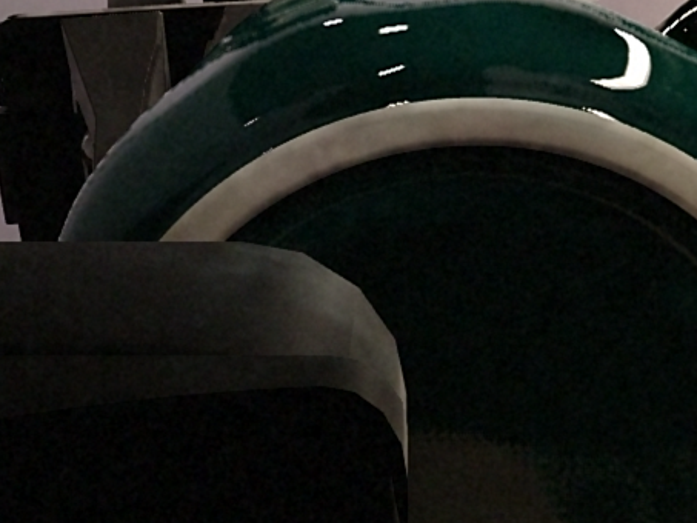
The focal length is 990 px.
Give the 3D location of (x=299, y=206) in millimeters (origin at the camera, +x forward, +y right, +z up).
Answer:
(82, -4, 5)

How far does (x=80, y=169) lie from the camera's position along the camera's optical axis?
0.750ft

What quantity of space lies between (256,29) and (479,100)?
0.140 feet

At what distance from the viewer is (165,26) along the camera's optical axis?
21.2cm

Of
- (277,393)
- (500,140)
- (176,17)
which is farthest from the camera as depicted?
(176,17)

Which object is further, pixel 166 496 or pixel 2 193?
pixel 2 193

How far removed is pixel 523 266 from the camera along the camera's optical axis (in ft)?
0.277

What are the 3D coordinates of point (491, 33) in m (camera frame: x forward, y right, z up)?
(0.080, 0.012, 0.019)

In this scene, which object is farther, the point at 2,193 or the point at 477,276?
the point at 2,193

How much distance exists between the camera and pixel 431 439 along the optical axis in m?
0.090

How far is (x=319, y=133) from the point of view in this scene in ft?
0.259

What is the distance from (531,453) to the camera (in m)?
0.090

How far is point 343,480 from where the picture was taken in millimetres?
20

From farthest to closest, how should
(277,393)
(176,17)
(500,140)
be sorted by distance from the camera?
1. (176,17)
2. (500,140)
3. (277,393)

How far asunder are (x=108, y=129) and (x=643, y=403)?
0.369 ft

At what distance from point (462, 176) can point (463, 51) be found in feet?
0.034

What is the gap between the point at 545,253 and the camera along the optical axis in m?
0.084

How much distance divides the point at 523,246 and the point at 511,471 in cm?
2.2

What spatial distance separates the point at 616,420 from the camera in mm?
89

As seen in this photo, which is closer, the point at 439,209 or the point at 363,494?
the point at 363,494

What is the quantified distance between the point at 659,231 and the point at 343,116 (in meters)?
0.029

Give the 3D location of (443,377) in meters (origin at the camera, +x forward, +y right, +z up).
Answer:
(0.088, 0.008, -0.010)

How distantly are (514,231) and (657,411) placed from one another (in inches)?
0.86
